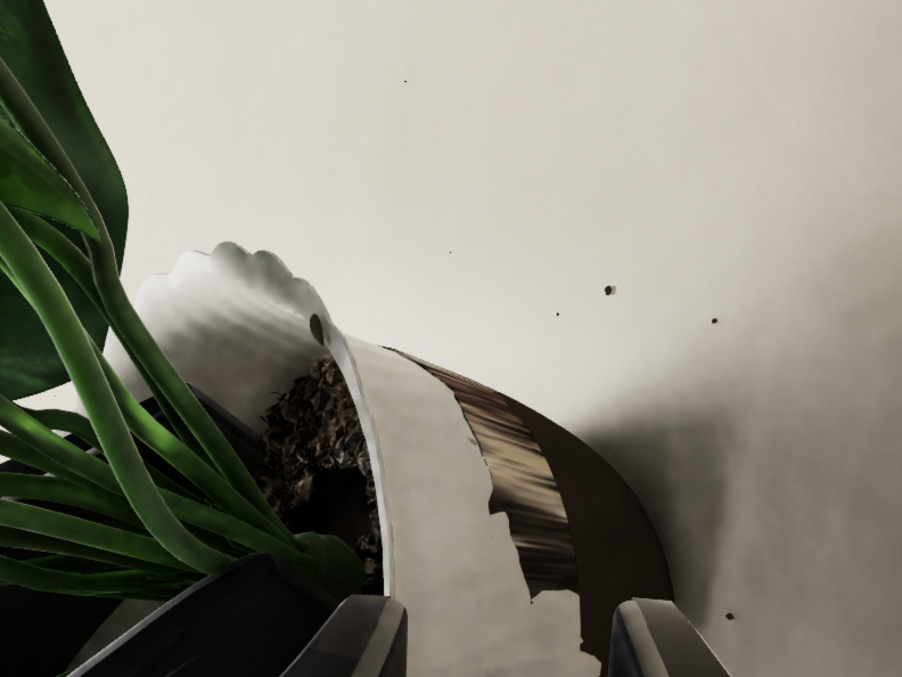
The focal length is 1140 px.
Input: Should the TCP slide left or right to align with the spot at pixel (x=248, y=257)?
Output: Left.
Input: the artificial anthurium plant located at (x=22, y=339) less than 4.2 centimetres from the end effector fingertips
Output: No.
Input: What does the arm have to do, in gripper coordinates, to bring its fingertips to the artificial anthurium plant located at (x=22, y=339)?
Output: Left by 7.3 centimetres, up by 1.9 centimetres, forward by 5.7 centimetres.
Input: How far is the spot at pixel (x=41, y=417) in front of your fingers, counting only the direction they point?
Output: Approximately 4.9 centimetres.
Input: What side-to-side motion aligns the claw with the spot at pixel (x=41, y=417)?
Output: Left by 6.8 centimetres.
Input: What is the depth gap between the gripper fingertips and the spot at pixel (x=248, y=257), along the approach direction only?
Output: Approximately 7.0 centimetres.
